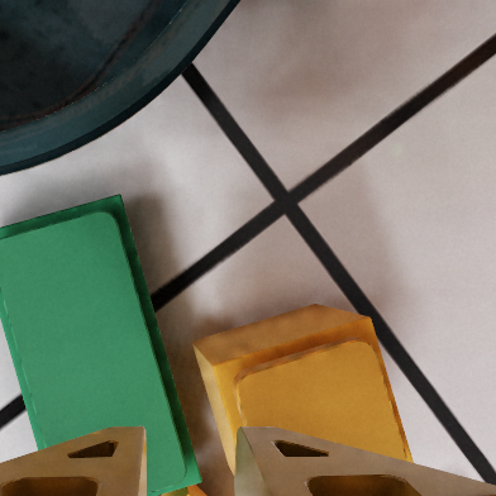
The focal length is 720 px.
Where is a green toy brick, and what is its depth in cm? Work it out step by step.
Pixel: (85, 270)
Endpoints: (17, 378), (161, 337)
Apparent size = sqrt((161 - 17)**2 + (378 - 337)**2) = 150 px
Actual size ~ 3.1 cm
Depth = focal length * actual size / apparent size = 720 * 3.1 / 150 = 14.9 cm
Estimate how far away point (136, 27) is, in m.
0.165
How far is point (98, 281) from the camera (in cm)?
14.8
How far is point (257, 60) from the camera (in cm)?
17.5
